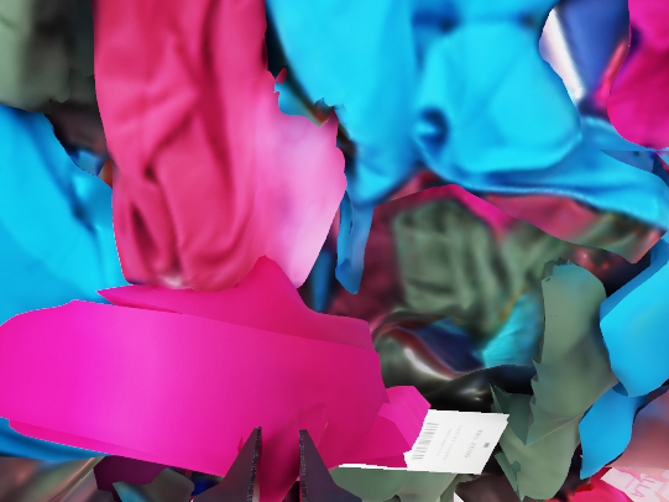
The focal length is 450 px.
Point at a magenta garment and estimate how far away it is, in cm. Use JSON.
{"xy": [79, 354], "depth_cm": 17.6}
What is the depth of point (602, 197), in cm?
18.4
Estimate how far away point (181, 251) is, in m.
0.171
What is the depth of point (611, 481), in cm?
28.3
